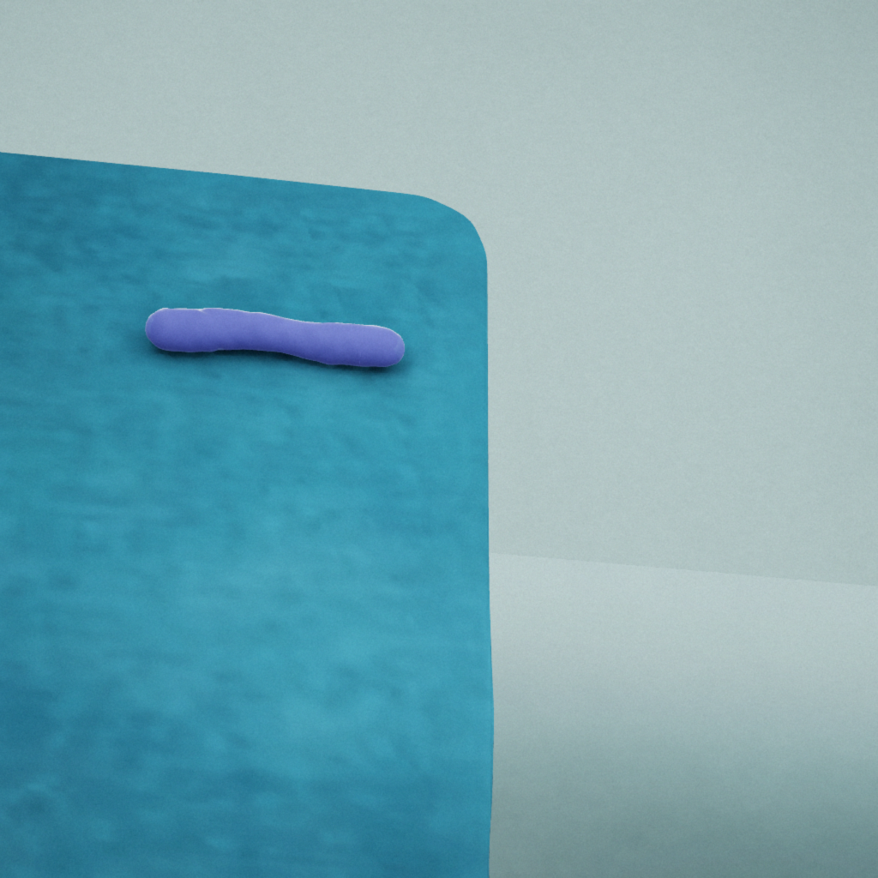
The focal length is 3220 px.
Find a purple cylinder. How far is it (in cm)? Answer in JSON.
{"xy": [195, 330], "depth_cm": 124.2}
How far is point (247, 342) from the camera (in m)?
1.248
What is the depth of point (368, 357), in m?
1.248
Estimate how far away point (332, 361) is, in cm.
125.0
